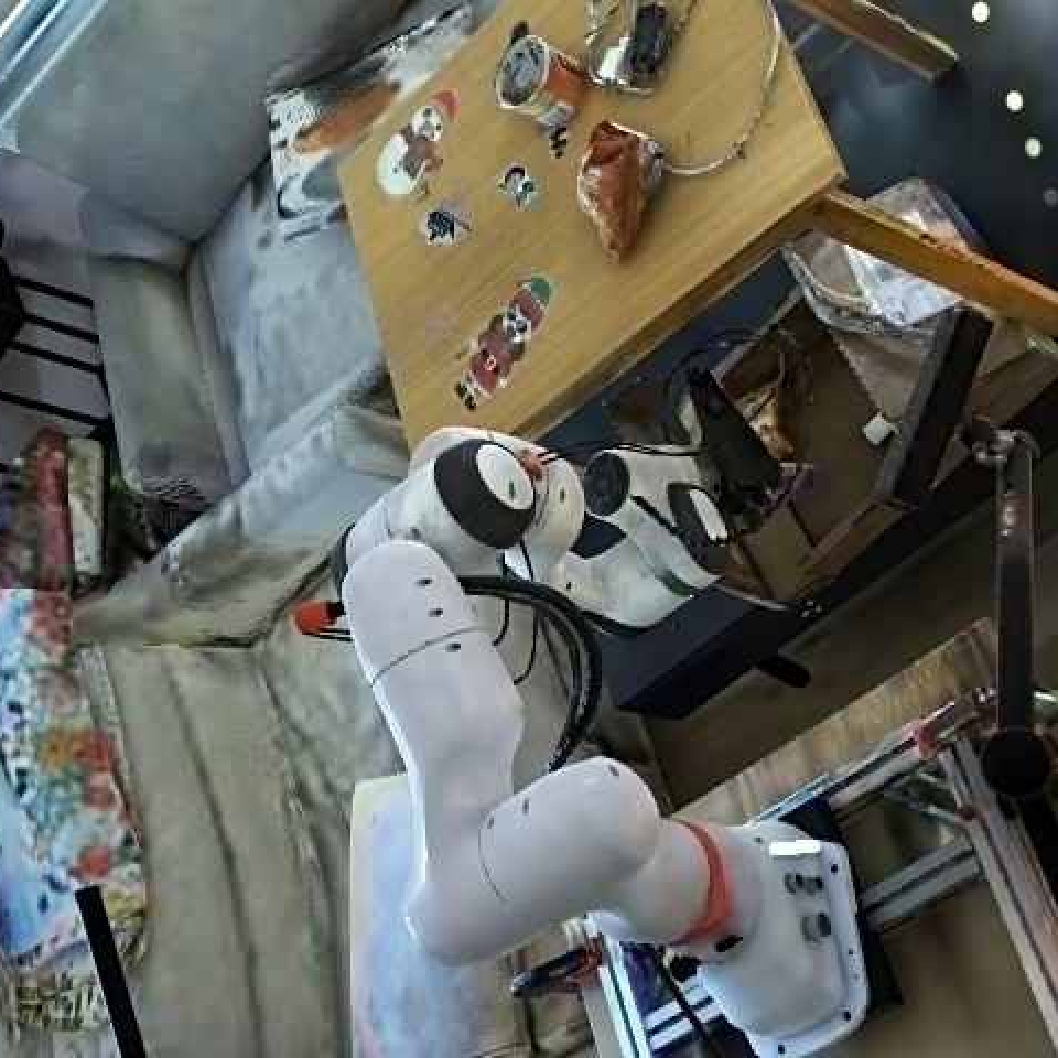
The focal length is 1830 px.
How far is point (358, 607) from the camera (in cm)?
155.0
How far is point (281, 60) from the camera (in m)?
3.232
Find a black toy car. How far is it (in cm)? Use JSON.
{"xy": [653, 20], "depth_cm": 189.7}
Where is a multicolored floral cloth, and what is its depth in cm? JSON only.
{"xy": [56, 757], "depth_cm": 291.2}
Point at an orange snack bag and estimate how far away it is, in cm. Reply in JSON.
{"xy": [611, 181], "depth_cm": 182.1}
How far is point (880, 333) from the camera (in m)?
2.097
